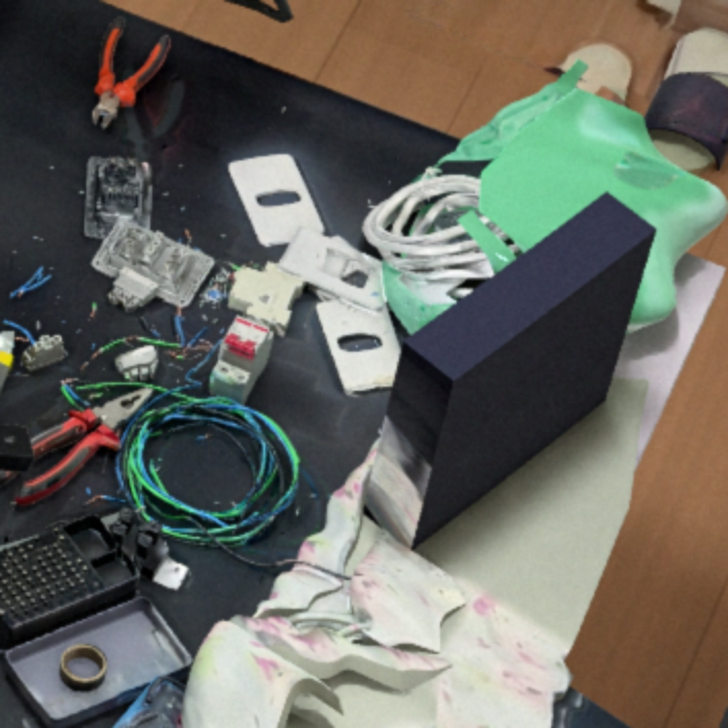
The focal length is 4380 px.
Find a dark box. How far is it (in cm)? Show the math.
Location: (506, 381)
Opposite edges: (370, 475), (647, 259)
Apparent size = √((647 - 370)² + (475 - 259)²) = 351 px
Physical size ≈ 34.6 cm
Depth = focal length · physical size / apparent size = 4380 · 34.6 / 351 = 431.8 cm
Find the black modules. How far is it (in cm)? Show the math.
Location: (147, 562)
Opposite edges: (121, 509), (178, 587)
Apparent size = √((178 - 121)² + (587 - 509)²) = 97 px
Physical size ≈ 9.4 cm
Depth = focal length · physical size / apparent size = 4380 · 9.4 / 97 = 424.5 cm
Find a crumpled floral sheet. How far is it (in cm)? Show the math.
Location: (328, 716)
Opposite edges: (234, 614), (551, 725)
Apparent size = √((551 - 234)² + (725 - 614)²) = 336 px
Physical size ≈ 32.8 cm
Depth = focal length · physical size / apparent size = 4380 · 32.8 / 336 = 427.6 cm
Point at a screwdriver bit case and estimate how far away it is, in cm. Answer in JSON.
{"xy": [149, 642], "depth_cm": 421.7}
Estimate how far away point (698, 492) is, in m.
5.471
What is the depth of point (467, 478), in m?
4.312
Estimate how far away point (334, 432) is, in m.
4.414
